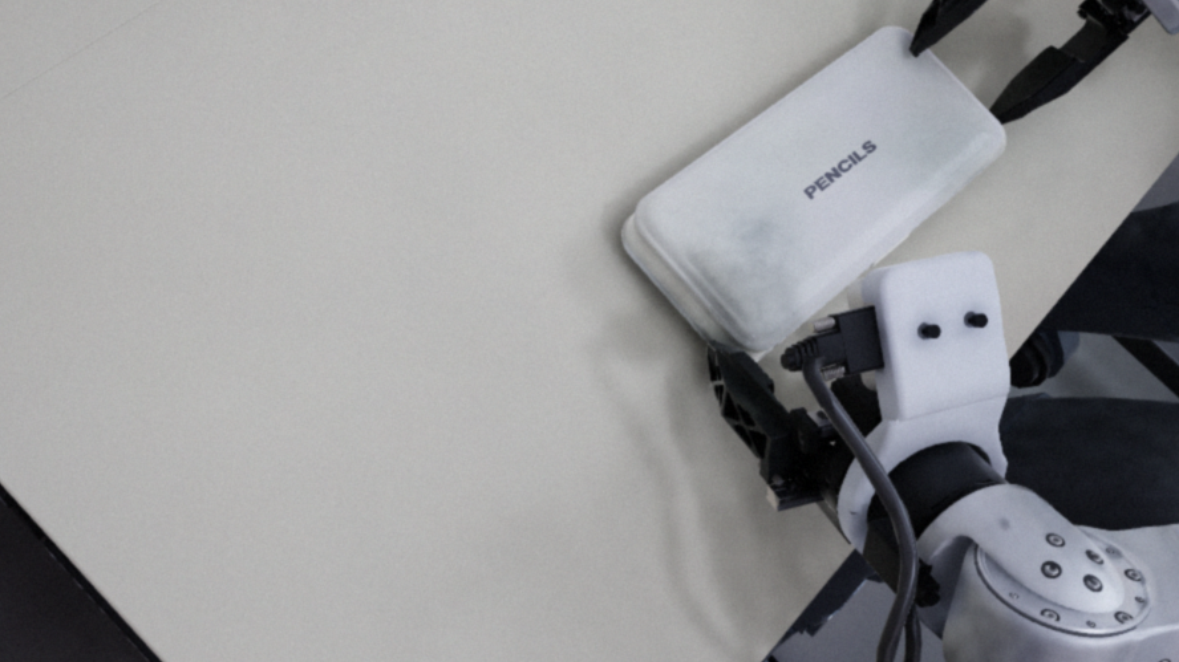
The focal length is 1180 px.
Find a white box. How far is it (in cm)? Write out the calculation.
Position in the image: (748, 200)
Endpoints: (755, 117), (876, 263)
Apparent size = √((876 − 755)² + (263 − 117)²) = 190 px
True size ≈ 8.9 cm
Depth = focal length × true size ÷ apparent size = 1180 × 8.9 ÷ 190 = 55.3 cm
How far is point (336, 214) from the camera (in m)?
0.523
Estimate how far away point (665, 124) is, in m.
0.581
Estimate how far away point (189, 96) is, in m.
0.530
